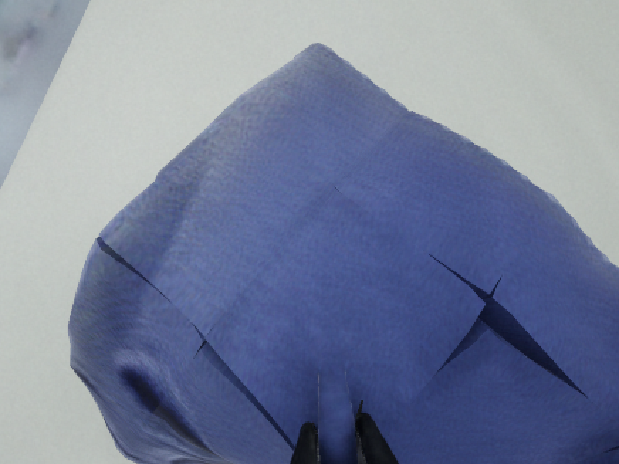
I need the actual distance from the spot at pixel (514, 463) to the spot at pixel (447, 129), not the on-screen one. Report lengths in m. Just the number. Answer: 0.14
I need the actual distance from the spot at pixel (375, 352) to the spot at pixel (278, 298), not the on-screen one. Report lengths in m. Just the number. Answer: 0.04
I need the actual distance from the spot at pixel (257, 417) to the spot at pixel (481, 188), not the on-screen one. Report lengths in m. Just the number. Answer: 0.12
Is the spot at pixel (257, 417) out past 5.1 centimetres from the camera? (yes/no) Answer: yes
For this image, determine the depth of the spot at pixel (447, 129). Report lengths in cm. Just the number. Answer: 13
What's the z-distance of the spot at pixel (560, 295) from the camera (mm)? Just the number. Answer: 110
